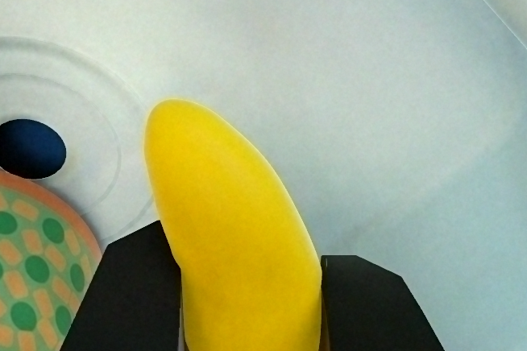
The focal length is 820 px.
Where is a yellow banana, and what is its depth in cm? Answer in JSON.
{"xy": [238, 209], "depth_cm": 11.1}
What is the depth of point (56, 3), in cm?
17.4
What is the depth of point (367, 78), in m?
0.183
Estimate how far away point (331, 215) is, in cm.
20.5
